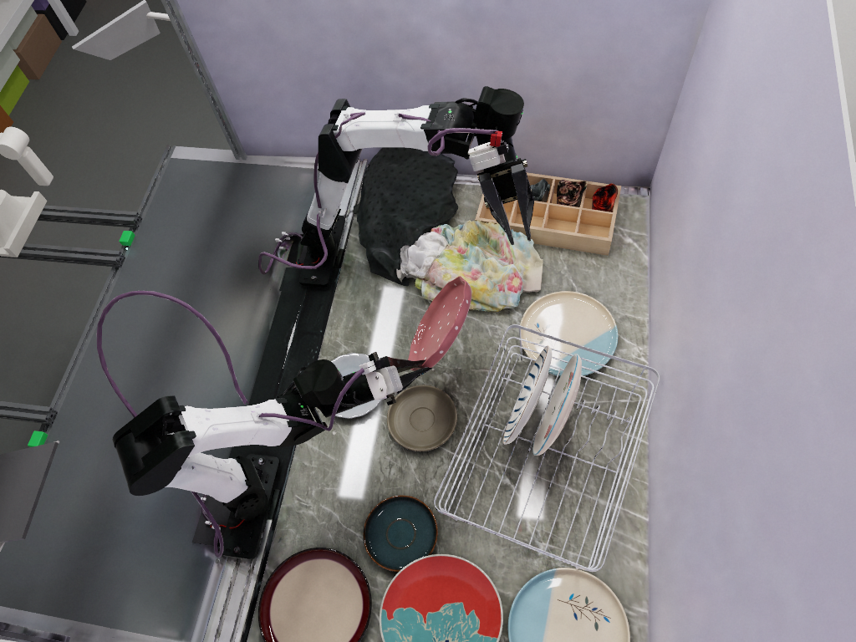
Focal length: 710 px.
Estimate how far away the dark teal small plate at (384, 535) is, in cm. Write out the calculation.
Real size ≈ 14.1 cm
Edge pixels: (365, 549), (432, 513)
Size in the image = sqrt((432 - 365)^2 + (549 - 513)^2) = 76 px
Distance = focal length * real size / size in the image = 710 * 14.1 / 76 = 131.7 cm
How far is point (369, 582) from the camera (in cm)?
130.7
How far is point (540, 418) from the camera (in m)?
1.435
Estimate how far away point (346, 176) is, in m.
1.331
